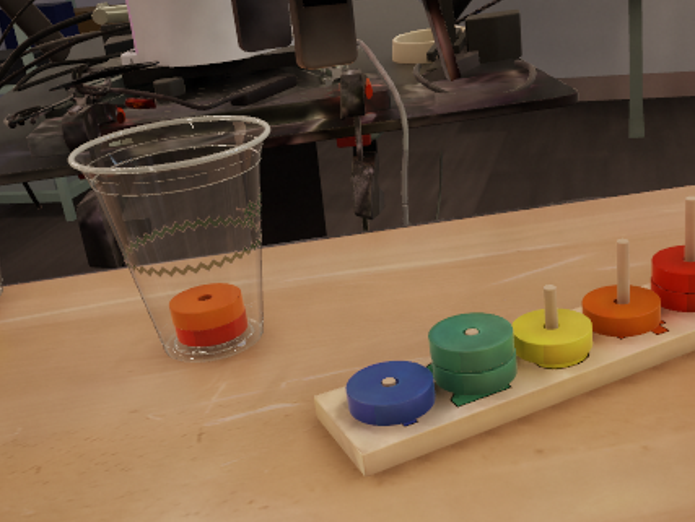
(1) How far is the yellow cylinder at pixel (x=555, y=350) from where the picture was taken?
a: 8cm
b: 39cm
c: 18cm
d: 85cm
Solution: b: 39cm
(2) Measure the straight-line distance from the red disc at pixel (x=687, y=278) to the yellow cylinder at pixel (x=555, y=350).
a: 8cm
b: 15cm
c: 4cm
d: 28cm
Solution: a: 8cm
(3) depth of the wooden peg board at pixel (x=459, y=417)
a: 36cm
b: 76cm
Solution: a: 36cm
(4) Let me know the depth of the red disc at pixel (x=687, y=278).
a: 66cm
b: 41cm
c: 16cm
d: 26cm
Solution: b: 41cm
